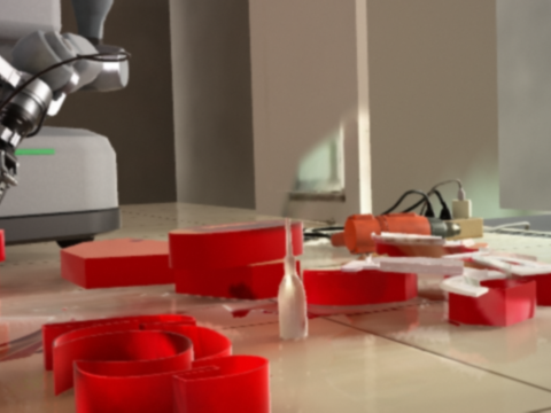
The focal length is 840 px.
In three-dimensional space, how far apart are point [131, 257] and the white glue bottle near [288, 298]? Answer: About 0.47 m
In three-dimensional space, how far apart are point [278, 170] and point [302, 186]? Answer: About 0.19 m
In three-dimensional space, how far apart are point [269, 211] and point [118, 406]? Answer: About 2.19 m
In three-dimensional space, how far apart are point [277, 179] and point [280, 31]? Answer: About 0.47 m
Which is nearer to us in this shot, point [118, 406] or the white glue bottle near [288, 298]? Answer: Point [118, 406]
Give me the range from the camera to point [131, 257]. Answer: About 1.28 m
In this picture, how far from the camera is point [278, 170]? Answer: About 2.71 m
